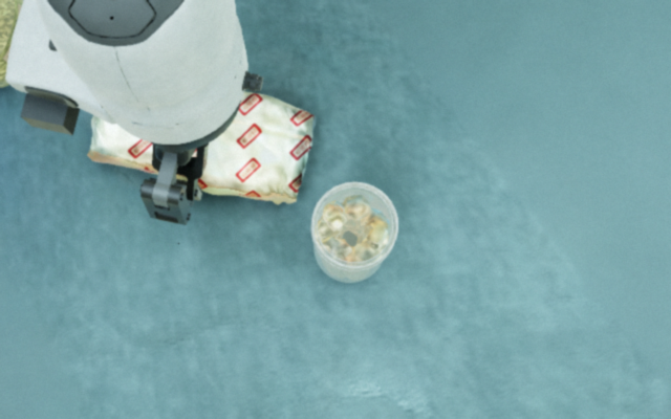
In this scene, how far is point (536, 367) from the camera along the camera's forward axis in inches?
30.25

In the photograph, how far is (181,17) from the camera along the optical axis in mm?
443

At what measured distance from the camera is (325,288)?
2.543 ft

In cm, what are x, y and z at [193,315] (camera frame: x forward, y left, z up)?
(77.0, 10.3, -7.8)

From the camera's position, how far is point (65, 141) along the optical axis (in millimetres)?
789

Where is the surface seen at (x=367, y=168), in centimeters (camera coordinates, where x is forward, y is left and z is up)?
(79.0, -2.4, 3.1)

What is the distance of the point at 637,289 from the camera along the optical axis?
77.9 centimetres

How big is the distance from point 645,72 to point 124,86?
467 millimetres

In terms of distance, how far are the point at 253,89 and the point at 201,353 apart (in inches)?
9.83

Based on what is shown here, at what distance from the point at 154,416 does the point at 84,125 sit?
0.22m

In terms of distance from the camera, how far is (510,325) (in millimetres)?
773

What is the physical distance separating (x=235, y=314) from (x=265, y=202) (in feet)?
0.28

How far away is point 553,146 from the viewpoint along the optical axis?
79.5 centimetres

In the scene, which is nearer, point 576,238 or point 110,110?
point 110,110

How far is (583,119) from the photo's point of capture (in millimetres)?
799

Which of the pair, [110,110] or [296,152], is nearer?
[110,110]
